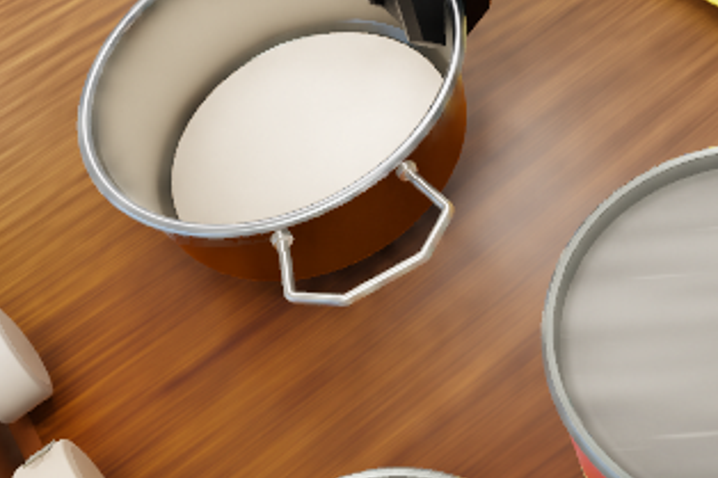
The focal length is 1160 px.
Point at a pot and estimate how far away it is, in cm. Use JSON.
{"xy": [232, 83], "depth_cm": 32.9}
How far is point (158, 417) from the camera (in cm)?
28.0
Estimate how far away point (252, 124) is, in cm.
31.7
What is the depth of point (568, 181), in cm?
29.6
